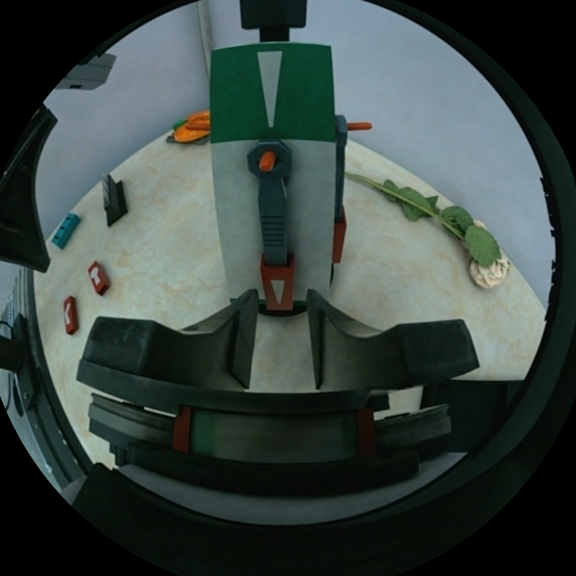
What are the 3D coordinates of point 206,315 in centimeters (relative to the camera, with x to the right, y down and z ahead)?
(-8.6, 2.9, 21.1)

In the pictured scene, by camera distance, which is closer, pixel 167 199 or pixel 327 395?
pixel 327 395

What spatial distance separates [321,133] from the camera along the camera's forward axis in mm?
67

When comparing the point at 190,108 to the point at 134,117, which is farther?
the point at 190,108

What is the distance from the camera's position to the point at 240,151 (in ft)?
0.24

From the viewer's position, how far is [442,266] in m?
0.24

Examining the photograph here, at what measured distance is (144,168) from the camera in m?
0.33

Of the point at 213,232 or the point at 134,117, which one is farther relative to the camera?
the point at 134,117

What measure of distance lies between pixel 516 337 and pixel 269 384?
395 mm

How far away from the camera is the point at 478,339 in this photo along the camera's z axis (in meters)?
0.20

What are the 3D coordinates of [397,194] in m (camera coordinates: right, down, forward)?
(0.163, -0.140, 0.265)

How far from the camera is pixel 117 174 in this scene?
329 mm

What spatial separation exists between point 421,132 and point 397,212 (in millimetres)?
171

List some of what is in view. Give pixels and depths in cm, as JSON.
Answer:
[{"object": "black stand", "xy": [112, 213], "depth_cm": 25.1}, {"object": "teal slotted block", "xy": [63, 240], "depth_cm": 24.5}, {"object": "red rectangular holder", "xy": [276, 282], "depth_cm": 13.8}]

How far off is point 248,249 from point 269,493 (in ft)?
0.41

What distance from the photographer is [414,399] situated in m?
0.18

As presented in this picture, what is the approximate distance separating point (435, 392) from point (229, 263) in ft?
0.75

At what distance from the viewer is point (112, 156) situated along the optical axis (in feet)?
1.15
